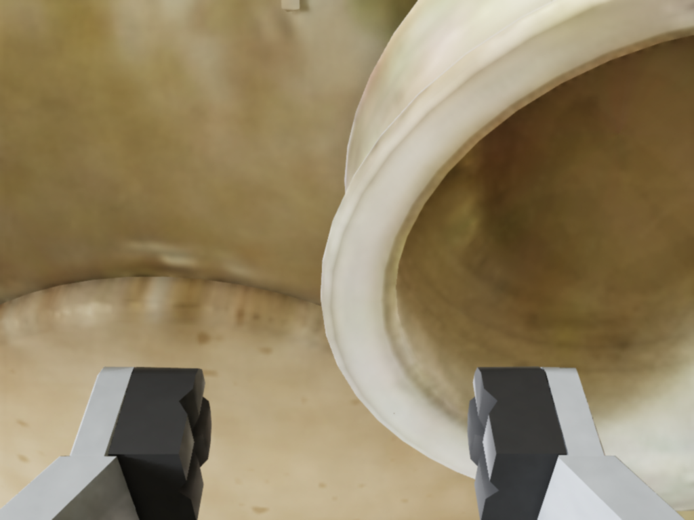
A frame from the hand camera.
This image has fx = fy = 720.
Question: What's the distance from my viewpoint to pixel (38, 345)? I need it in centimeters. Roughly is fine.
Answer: About 23 centimeters from the camera.

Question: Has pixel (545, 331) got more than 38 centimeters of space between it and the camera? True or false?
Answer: false

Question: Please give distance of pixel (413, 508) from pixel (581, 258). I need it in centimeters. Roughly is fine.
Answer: It comes to 13 centimeters.

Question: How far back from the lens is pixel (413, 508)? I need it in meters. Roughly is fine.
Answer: Maybe 0.28 meters.

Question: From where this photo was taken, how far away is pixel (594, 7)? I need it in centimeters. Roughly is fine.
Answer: Roughly 9 centimeters from the viewpoint.

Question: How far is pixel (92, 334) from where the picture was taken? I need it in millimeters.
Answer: 227 millimeters from the camera.

